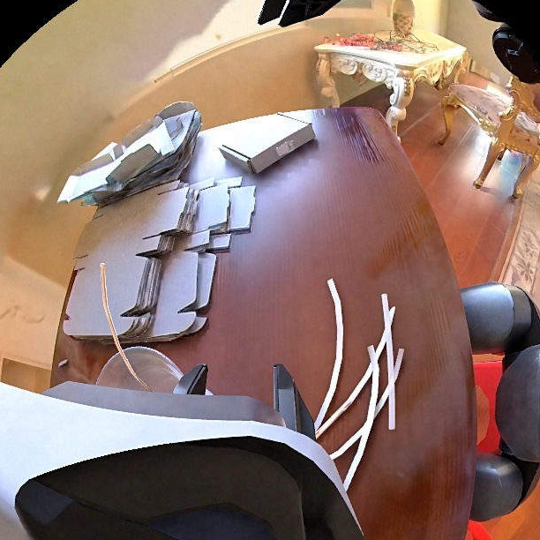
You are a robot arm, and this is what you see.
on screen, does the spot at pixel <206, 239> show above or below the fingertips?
Above.
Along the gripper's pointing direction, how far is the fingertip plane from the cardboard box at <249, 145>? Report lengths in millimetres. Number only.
306
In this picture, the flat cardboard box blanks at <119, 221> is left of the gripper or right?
left
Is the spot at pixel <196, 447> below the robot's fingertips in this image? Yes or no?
Yes.
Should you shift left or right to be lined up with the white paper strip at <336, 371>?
right
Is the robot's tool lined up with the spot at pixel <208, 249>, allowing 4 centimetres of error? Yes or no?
No.
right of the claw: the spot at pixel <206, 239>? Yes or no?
No.
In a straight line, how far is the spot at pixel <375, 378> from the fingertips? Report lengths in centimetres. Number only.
13.1
